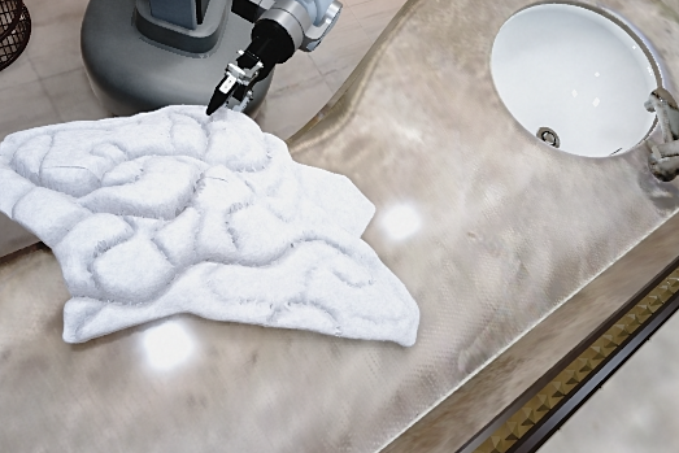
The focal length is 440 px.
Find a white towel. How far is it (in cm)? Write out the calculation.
Location: (213, 245)
Opposite edges: (14, 222), (366, 227)
Size in pixels = √((366 - 14)² + (227 - 222)²) = 352 px
Actual size ≈ 41.6 cm
Depth = focal length · actual size / size in pixels = 440 · 41.6 / 352 = 52.0 cm
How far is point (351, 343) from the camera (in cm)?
56.6
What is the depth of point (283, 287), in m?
0.536
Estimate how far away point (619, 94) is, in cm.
99.4
